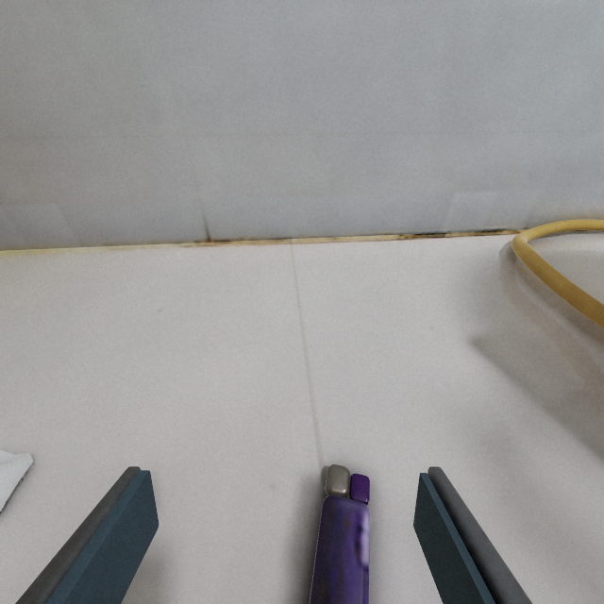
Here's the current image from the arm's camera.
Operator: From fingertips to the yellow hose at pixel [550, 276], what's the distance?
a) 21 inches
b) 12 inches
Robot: b)
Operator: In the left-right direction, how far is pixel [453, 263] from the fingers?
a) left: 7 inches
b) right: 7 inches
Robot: b)
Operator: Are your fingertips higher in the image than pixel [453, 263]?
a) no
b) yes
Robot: a)
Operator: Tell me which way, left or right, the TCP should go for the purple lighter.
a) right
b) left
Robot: a)
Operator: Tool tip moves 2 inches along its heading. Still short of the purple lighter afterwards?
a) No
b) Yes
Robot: a)
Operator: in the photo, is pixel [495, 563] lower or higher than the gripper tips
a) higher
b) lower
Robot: b)
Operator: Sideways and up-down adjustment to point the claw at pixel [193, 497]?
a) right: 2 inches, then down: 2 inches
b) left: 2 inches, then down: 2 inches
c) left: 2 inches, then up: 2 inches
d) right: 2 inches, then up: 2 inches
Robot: b)
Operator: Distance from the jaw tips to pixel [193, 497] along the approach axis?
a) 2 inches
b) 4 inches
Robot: a)
